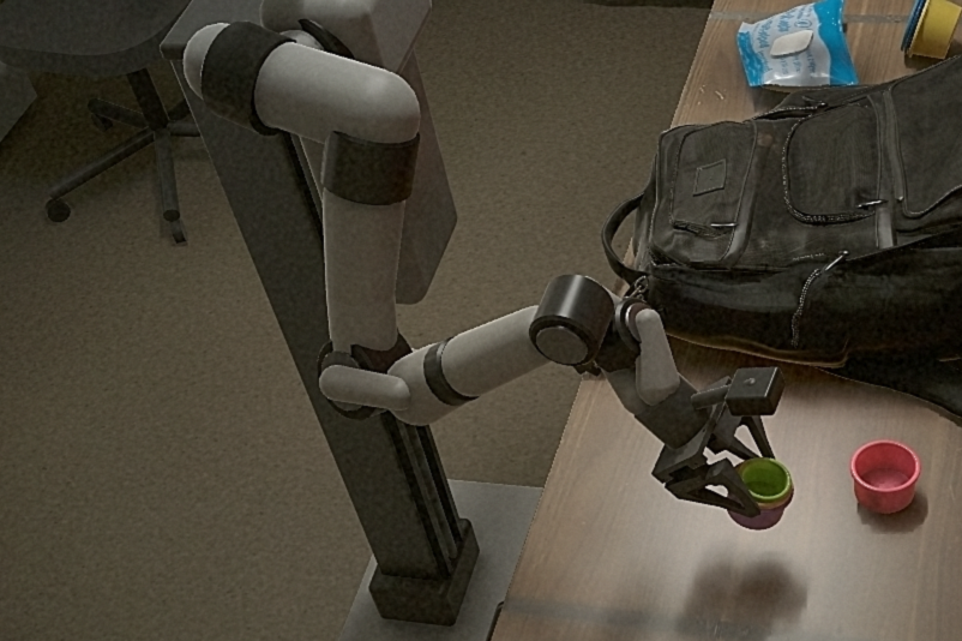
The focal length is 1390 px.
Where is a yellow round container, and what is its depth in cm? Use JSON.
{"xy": [941, 30], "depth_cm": 181.2}
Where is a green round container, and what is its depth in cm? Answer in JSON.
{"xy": [769, 472], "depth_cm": 132.4}
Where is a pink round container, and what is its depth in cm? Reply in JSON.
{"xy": [884, 472], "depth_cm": 141.6}
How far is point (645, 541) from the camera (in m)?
1.405
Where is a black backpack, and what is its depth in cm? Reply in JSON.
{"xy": [815, 232], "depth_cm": 147.3}
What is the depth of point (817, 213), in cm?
147.9
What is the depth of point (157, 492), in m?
2.766
